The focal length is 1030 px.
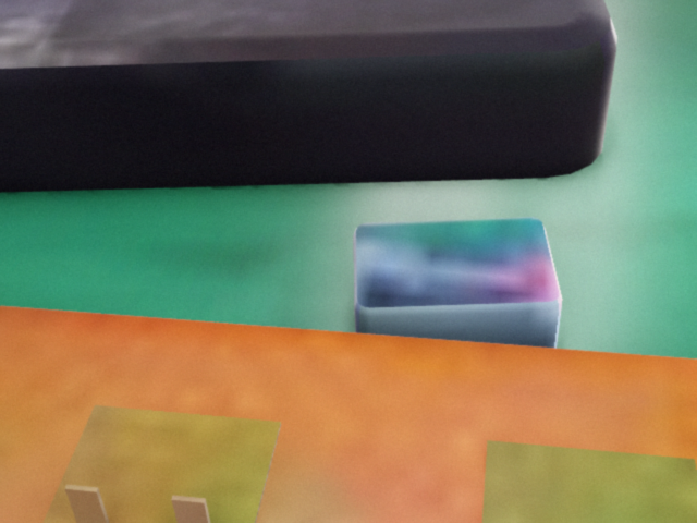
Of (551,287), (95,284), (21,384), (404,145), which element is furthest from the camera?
(404,145)

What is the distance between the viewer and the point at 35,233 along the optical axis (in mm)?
316

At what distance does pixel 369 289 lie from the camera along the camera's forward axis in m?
0.258

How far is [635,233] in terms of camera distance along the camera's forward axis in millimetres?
304

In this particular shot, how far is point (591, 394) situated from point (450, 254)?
0.064 metres

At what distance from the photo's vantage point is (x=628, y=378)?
0.218m

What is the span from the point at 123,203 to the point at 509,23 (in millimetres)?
131

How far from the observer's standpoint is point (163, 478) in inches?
7.96

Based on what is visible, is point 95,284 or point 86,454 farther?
point 95,284

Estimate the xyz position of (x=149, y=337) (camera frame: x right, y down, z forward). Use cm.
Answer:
(-4.5, 1.7, 23.4)

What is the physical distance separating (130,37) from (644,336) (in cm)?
17.2

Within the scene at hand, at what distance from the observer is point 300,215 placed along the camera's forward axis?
31.8 centimetres

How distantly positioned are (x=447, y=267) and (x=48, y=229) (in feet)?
0.426

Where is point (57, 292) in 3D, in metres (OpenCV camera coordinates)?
(-0.083, 0.009, 0.295)

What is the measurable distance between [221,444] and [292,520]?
0.077ft

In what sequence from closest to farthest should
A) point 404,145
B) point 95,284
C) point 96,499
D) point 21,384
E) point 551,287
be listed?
point 96,499 → point 21,384 → point 551,287 → point 95,284 → point 404,145

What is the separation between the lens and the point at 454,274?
0.261 m

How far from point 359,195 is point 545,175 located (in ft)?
0.192

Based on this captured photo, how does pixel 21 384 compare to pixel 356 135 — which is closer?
pixel 21 384

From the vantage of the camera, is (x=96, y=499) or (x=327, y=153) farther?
(x=327, y=153)

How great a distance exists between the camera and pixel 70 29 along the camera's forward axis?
317mm

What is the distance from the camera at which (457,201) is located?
1.049 ft

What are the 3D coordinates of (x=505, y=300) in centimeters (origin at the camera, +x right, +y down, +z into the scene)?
(3.9, 0.9, 25.3)
